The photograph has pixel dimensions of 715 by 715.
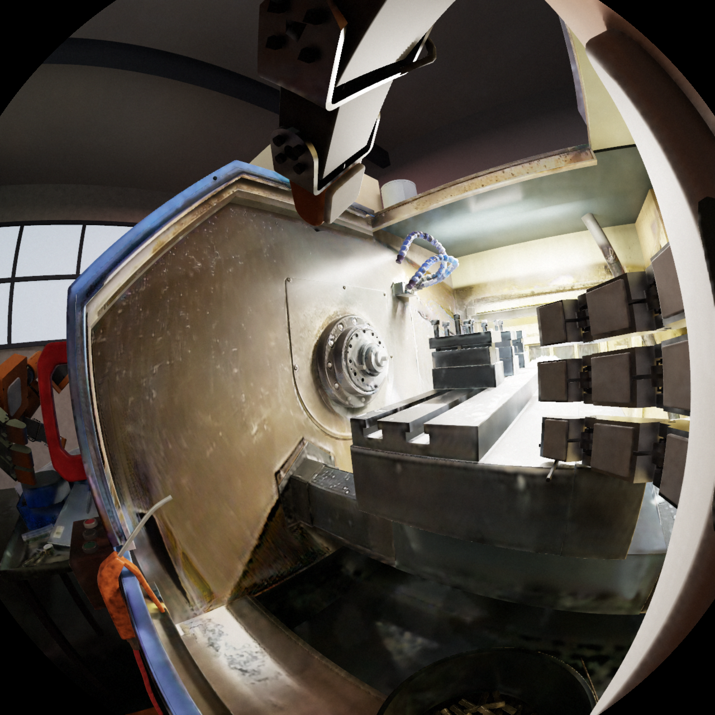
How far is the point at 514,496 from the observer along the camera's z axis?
18.2cm

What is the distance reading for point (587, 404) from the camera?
0.287 metres

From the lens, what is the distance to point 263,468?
0.464 m

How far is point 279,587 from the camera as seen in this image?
1.500ft

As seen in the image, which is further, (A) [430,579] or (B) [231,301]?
(B) [231,301]

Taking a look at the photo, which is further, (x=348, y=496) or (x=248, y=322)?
(x=248, y=322)

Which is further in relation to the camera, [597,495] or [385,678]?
[385,678]

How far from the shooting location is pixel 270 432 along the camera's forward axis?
0.483m

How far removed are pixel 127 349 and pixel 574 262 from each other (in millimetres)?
1179

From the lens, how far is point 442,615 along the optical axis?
46.3 cm

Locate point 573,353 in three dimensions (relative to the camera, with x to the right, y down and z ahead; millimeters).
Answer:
(754, -13, 849)

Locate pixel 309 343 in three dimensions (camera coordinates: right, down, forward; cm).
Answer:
(-9.1, -2.6, 55.9)

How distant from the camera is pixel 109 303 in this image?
0.284 meters

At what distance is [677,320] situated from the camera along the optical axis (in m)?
0.068

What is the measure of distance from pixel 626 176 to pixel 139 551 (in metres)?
1.157

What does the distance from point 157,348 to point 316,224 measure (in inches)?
13.86

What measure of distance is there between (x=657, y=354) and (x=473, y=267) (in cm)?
104.7
